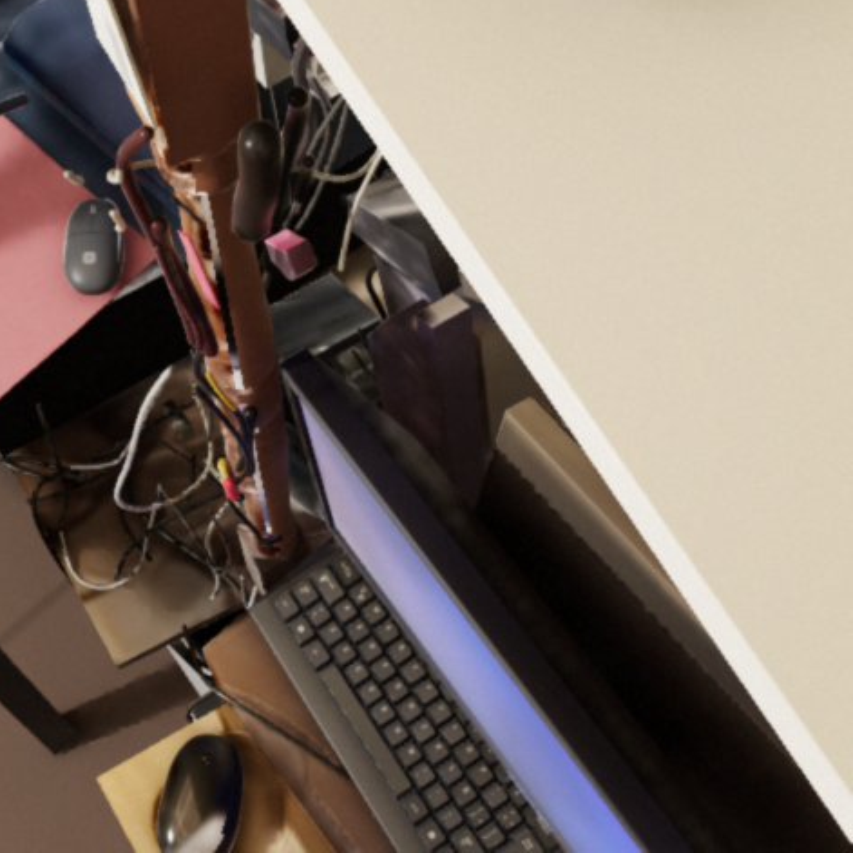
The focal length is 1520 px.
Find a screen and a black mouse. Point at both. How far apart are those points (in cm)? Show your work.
Screen: at (567, 781), depth ≈ 96.1 cm
Black mouse: at (210, 766), depth ≈ 123.3 cm
Difference across the image ≈ 24.3 cm
Depth difference = 123.3 − 96.1 = 27.2 cm
Distance = √(difference across the image² + depth difference²) = √(24.3² + 27.2²) = 36.5 cm
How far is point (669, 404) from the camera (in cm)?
45.6
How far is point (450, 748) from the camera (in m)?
1.247
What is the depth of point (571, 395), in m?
0.461
